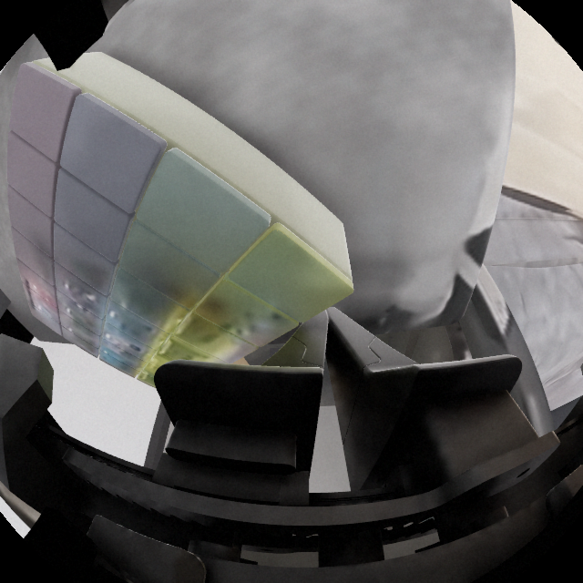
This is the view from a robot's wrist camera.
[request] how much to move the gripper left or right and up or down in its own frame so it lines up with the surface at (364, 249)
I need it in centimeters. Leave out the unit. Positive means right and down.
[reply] [2.1, -2.7]
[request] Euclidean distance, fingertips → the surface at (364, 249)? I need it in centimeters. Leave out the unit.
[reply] 3.9
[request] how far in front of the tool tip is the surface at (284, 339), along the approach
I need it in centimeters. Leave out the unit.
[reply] 4.9
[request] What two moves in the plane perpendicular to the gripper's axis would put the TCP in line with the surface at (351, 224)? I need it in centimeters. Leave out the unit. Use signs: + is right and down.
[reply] [1.2, -3.9]
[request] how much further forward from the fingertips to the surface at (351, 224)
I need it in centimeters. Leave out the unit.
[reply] 1.5
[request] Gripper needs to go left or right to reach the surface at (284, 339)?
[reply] left
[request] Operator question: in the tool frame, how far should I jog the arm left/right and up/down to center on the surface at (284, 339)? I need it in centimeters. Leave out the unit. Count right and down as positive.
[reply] [-2.1, 4.6]
